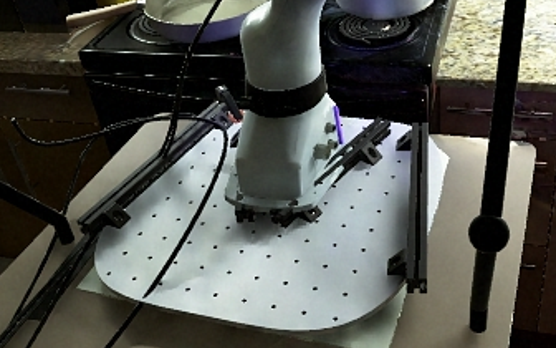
**Question:** Where along the depth axis is the spot at pixel (432, 47), counting from the camera? Answer in a sentence.
**Answer:** Its depth is about 1316 mm.

**Question:** How far off is the spot at pixel (316, 234) from whoever took this picture? Tell me briefly.
**Answer:** 946 mm.

**Question:** How far back from the lens is the spot at pixel (335, 154)? Tell me briefly.
**Answer:** Approximately 1047 mm.

**Question:** Would you say the spot at pixel (532, 251) is behind the spot at pixel (144, 201), depth-wise, from the camera's view? (yes/no)
**Answer:** Yes.

